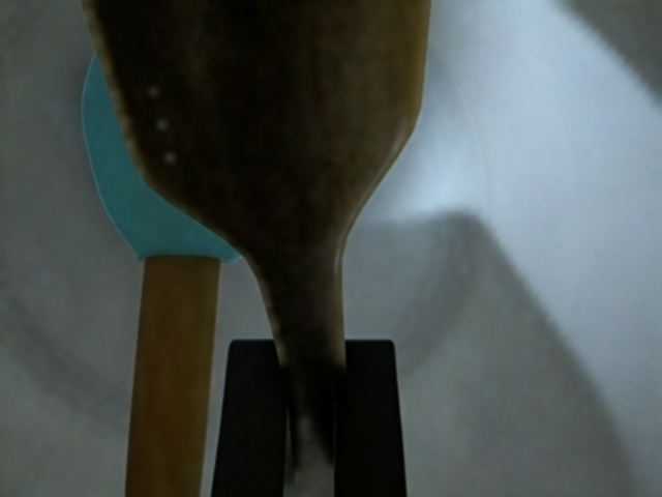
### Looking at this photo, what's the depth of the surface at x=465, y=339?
Around 25.0 cm.

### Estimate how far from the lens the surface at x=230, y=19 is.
Around 5.7 cm.

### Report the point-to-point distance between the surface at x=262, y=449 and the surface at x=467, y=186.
Around 18.2 cm.

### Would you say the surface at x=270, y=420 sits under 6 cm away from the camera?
No.

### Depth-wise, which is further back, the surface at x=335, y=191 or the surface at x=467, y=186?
The surface at x=467, y=186.

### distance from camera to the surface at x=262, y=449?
Around 7.9 cm.

